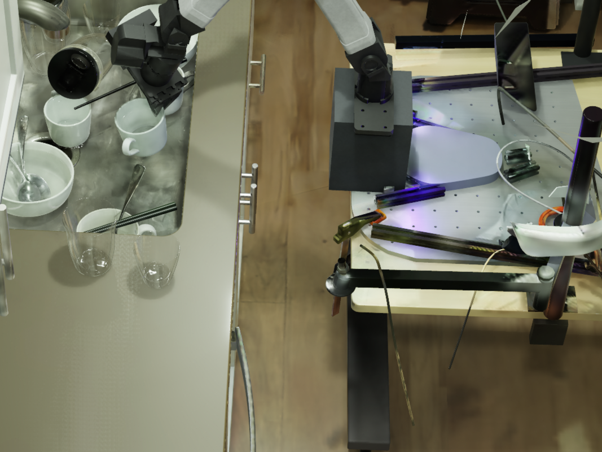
Any idea how far the white curved band located at (568, 237) is from the small glass located at (159, 273)? They're about 2 feet apart.
If I'm looking through this camera, how far away is the white curved band located at (568, 237)? Roughly 9 feet from the viewpoint.
From this vantage point, how far off is the clear glass located at (94, 255)? Approximately 9 feet.
In this picture, how far from the camera is the surface at (321, 253)? That's 14 feet.
For this image, is the white mug located at (141, 140) less than 14 feet away from the camera? Yes.
What is the distance between the camera and the small glass located at (159, 273)? 9 feet.
What's the depth of the surface at (66, 398) in this frame? About 9 feet from the camera.
Estimate the extra distance from the camera to the surface at (406, 439) compared with the surface at (207, 367). Roughly 3 feet.
